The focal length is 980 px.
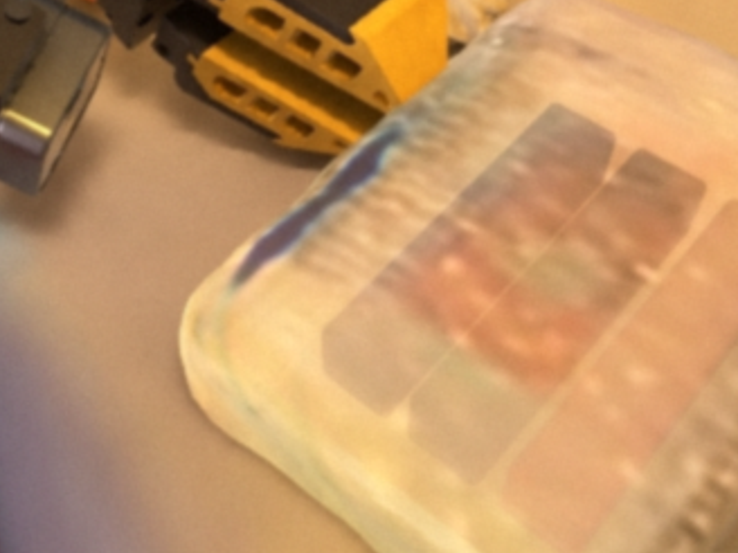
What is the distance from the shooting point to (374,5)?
24.6 cm

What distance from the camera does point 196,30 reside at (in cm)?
28.0

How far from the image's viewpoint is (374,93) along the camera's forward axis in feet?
0.859

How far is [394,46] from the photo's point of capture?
9.90 inches

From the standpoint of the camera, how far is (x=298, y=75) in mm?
287

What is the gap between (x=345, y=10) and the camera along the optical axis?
0.797 feet

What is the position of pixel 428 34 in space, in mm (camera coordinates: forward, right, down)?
(259, 16, -64)

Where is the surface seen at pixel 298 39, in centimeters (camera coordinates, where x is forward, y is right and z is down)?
(26.0, -1.9, -6.3)

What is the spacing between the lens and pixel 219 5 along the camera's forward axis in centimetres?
25.3

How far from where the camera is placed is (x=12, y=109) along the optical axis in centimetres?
23.1

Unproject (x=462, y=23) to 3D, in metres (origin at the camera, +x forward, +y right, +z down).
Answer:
(0.336, 0.032, -0.087)

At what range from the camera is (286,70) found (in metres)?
0.286
